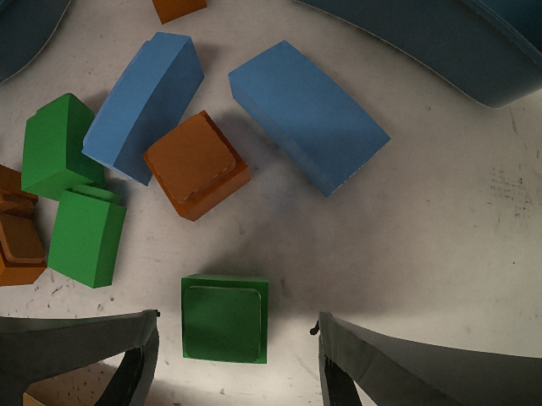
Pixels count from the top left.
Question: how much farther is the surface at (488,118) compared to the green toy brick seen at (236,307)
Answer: 43 millimetres.

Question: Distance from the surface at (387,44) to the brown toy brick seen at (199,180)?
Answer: 139 millimetres.

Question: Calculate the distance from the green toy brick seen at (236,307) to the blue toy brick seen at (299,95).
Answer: 82 millimetres.

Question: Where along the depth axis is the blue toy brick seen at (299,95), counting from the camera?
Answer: 98 millimetres.

